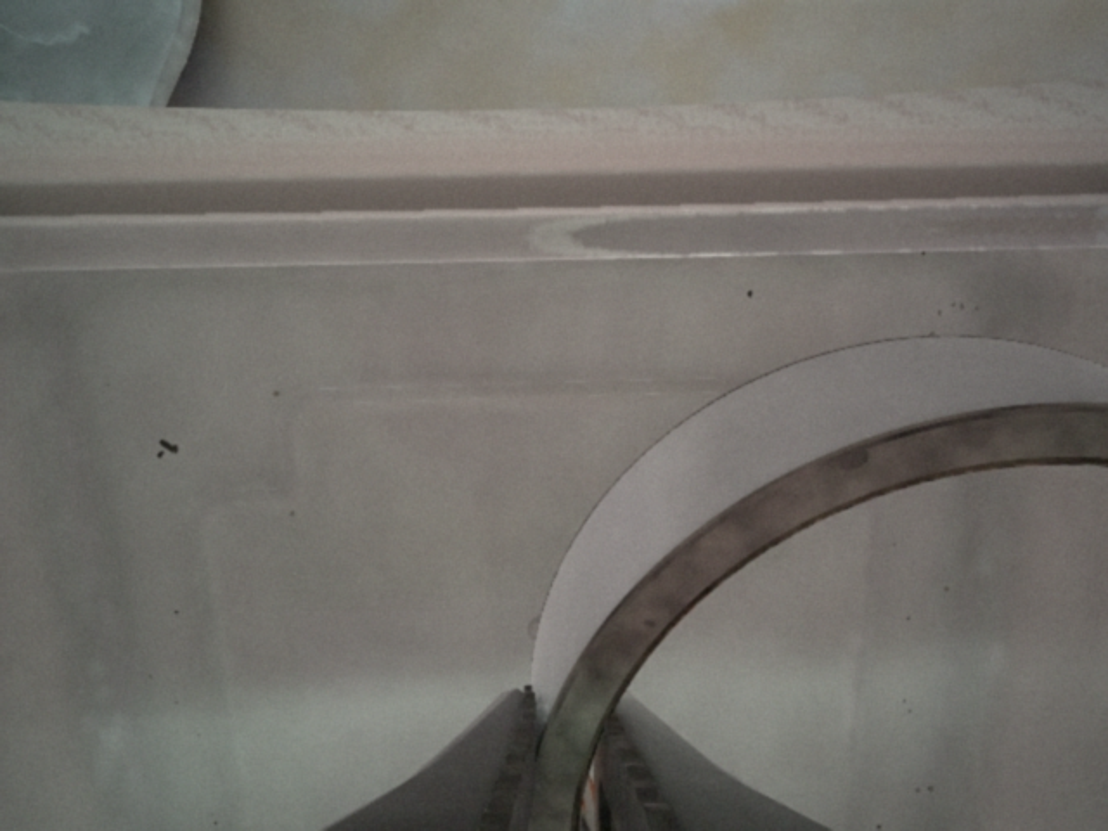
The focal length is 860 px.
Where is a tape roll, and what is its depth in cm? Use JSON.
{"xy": [902, 419], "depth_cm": 7.0}
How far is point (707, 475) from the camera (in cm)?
7.9
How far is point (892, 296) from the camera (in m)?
0.16
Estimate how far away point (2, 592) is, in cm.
15.1
